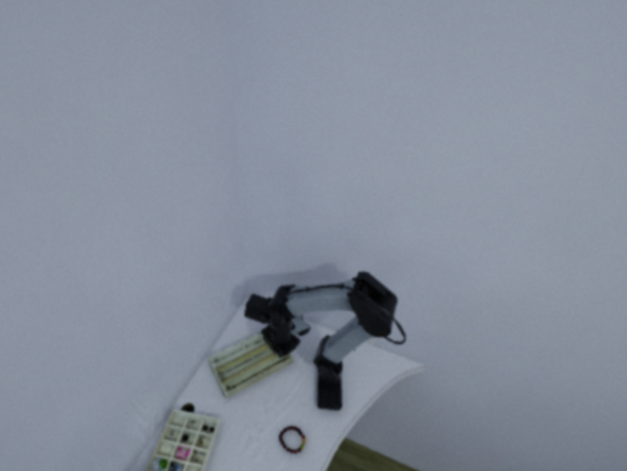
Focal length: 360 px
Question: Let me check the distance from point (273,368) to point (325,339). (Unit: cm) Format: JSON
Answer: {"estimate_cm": 20.2}

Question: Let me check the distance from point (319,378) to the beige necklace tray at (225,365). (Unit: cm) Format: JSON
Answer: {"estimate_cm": 29.2}

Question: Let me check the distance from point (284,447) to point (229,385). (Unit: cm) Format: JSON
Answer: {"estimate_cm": 23.4}

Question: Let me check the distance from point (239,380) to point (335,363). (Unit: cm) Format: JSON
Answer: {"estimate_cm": 30.5}

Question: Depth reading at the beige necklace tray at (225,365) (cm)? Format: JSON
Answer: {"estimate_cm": 108.6}

